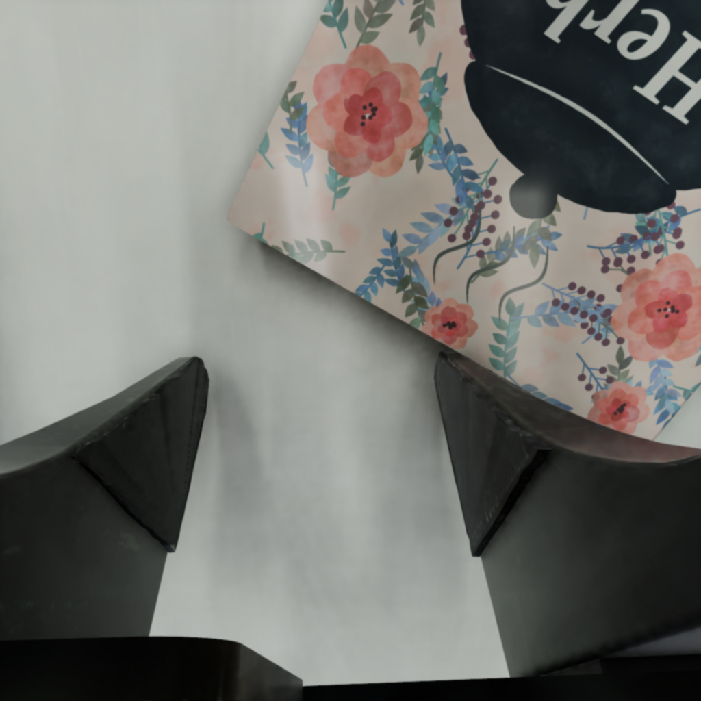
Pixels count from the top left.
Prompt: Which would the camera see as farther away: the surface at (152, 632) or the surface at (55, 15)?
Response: the surface at (152, 632)

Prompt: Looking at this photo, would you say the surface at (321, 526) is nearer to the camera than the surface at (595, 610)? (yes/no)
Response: no

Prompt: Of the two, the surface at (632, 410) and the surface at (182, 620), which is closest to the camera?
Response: the surface at (632, 410)

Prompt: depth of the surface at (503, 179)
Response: approximately 0.125 m

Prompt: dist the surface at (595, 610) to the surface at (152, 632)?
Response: approximately 0.190 m

